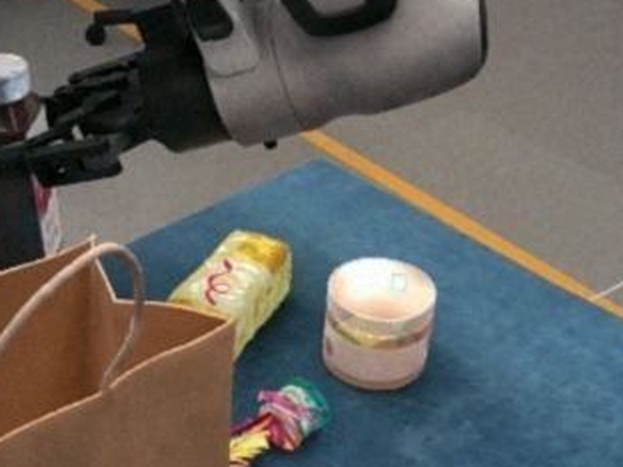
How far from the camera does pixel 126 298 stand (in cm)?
91.8

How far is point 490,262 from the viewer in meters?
0.999

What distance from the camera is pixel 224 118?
0.695 meters

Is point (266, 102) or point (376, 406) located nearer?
point (266, 102)

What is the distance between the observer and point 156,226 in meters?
2.305

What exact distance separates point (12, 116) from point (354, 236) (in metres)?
0.379

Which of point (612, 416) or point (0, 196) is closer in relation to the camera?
point (0, 196)

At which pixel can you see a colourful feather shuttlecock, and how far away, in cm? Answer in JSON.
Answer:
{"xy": [294, 404], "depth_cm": 76.9}

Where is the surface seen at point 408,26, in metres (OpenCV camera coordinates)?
(0.058, -0.125, 0.656)

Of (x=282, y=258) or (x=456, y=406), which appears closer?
(x=456, y=406)

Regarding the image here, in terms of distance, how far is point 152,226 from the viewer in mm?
2304

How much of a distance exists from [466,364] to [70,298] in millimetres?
410

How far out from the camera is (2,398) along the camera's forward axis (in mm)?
560

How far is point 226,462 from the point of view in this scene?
54.2 centimetres

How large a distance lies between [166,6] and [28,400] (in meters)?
0.242

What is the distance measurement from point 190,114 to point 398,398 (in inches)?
11.14

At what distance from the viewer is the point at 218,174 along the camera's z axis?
249.7 cm

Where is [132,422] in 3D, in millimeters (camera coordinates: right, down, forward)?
(-77, 82, 476)
